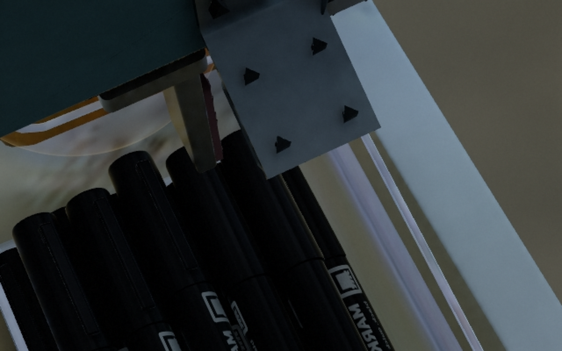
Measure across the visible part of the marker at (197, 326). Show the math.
Actual span ≈ 1.3 cm
Edge pixels: (182, 334), (225, 314)
Apparent span = sqrt((225 - 182)^2 + (334 - 314)^2) = 47 px
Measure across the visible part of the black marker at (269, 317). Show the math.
Actual span ≈ 1.4 cm
Edge pixels: (242, 330), (285, 310)
Apparent span = sqrt((285 - 242)^2 + (330 - 310)^2) = 47 px
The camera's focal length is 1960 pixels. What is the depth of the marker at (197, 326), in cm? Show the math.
Depth = focal length * actual span / apparent span = 1960 * 1.3 / 47 = 54.2 cm
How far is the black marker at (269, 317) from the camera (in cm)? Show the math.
Depth = focal length * actual span / apparent span = 1960 * 1.4 / 47 = 58.4 cm
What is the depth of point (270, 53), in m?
0.420
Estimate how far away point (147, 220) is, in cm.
56.4
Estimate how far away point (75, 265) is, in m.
0.562
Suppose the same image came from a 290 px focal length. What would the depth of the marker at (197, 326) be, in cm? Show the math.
Depth = focal length * actual span / apparent span = 290 * 1.3 / 47 = 8.0 cm
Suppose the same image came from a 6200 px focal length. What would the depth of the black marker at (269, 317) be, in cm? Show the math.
Depth = focal length * actual span / apparent span = 6200 * 1.4 / 47 = 184.7 cm
